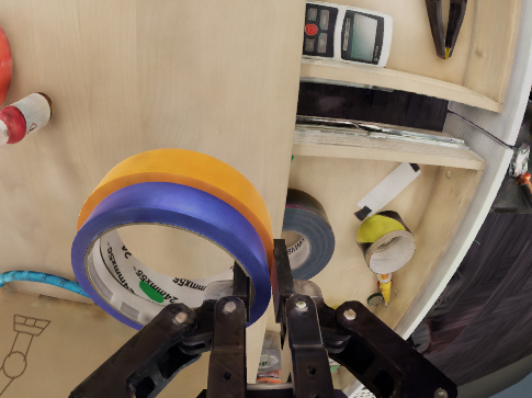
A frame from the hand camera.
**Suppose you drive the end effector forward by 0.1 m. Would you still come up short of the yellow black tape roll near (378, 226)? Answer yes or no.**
yes

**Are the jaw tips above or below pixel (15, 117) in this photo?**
below

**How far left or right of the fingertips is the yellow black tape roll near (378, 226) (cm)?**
right by 19.1 cm

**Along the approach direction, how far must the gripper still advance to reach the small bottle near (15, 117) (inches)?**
1.5 in

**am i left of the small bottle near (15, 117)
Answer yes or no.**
no

